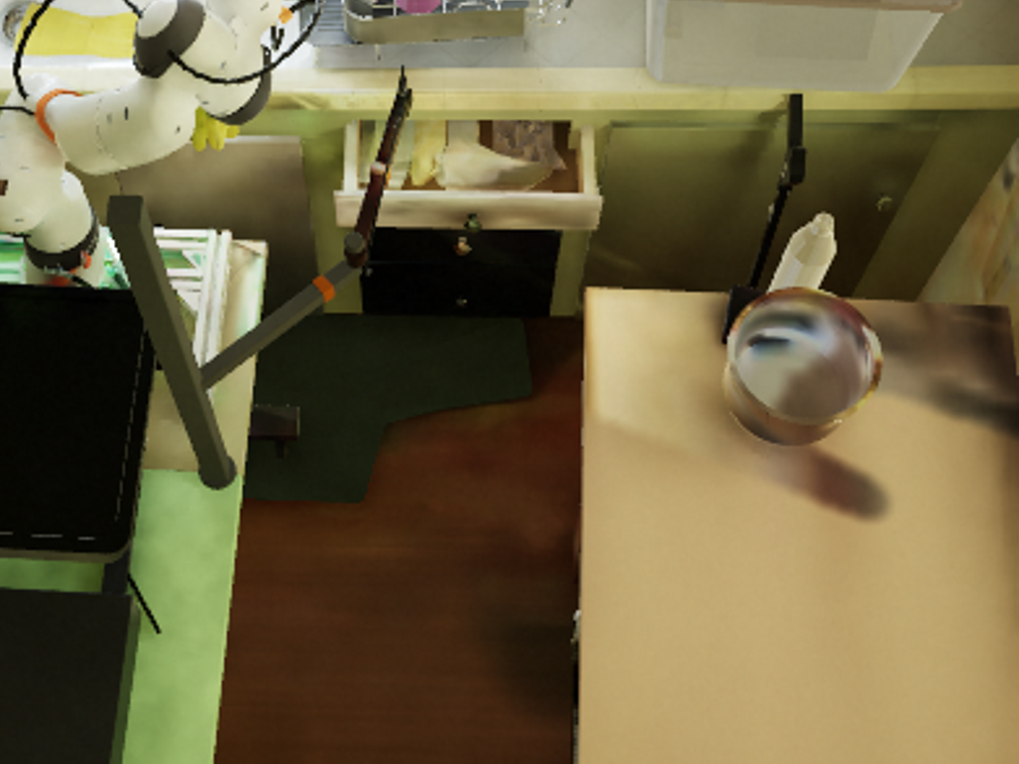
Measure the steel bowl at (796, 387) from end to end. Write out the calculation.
Actual size: about 22.6 cm
Opposite edges: (803, 287), (803, 445)
Size in the image = 445 - 287 = 158 px
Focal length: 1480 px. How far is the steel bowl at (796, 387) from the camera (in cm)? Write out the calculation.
Distance from the camera = focal length * actual size / size in the image = 1480 * 22.6 / 158 = 211.7 cm
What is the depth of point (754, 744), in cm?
200.3
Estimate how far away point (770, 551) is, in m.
2.119
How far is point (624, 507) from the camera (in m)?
2.159
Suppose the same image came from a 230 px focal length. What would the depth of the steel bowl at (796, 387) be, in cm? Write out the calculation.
Distance from the camera = focal length * actual size / size in the image = 230 * 22.6 / 158 = 32.9 cm
